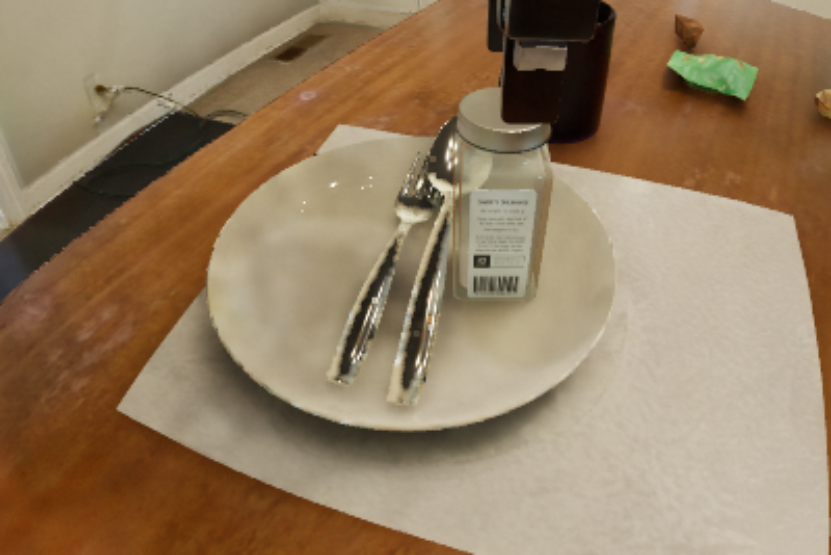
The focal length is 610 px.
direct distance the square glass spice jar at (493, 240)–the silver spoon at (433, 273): 4.0 cm
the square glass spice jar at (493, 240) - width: 4.5 cm
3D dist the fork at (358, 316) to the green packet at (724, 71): 42.0 cm
